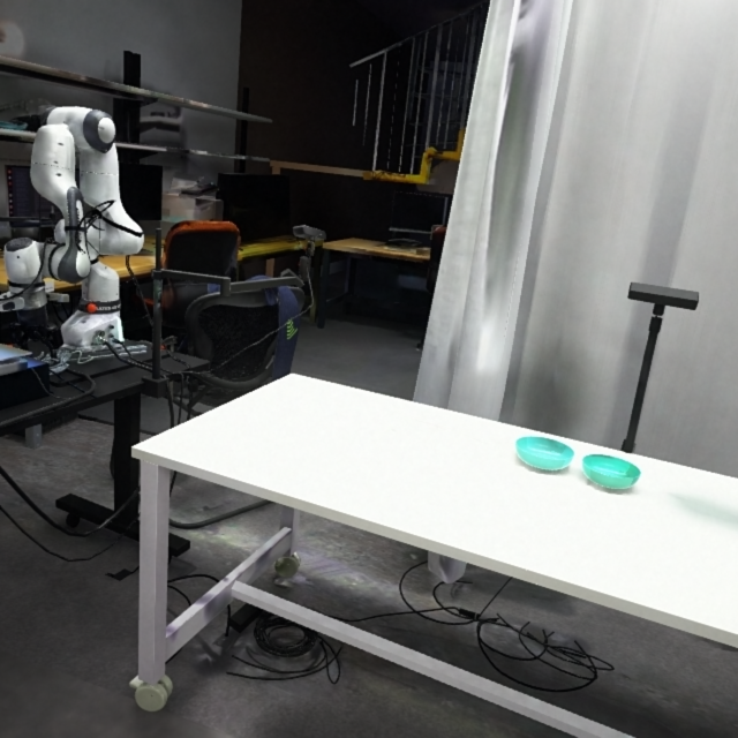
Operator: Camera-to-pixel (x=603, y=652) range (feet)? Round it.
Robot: 7 feet
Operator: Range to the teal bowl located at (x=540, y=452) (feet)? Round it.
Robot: 6 feet
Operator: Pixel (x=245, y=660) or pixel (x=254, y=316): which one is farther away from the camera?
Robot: Pixel (x=254, y=316)
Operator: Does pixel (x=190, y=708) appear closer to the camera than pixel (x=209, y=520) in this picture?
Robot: Yes
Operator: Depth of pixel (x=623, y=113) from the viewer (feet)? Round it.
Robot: 7 feet
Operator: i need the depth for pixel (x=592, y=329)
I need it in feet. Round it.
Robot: 7 feet
